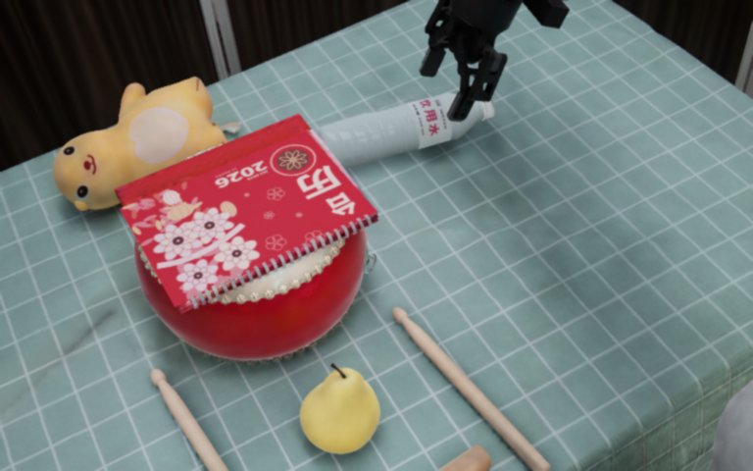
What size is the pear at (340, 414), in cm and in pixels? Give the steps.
Physical size ≈ 7.7 cm
Edge pixels: (315, 446), (366, 381)
Size in pixels = √((366 - 315)² + (446 - 381)²) = 83 px
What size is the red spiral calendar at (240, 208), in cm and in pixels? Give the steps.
Physical size ≈ 21.4 cm
Edge pixels: (145, 253), (339, 162)
Size in pixels = √((339 - 145)² + (253 - 162)²) = 214 px
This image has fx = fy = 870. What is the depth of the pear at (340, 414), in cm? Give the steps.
Distance from the camera = focal length · physical size / size in pixels = 870 · 7.7 / 83 = 80.7 cm
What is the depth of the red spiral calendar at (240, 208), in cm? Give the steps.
Distance from the camera = focal length · physical size / size in pixels = 870 · 21.4 / 214 = 87.0 cm
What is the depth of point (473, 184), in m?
1.075
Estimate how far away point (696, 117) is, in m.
1.131
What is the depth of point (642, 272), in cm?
97.4
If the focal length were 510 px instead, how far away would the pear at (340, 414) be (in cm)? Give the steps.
Distance from the camera = focal length · physical size / size in pixels = 510 · 7.7 / 83 = 47.3 cm
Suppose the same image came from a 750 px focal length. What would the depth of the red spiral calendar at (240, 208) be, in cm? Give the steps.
Distance from the camera = focal length · physical size / size in pixels = 750 · 21.4 / 214 = 75.0 cm
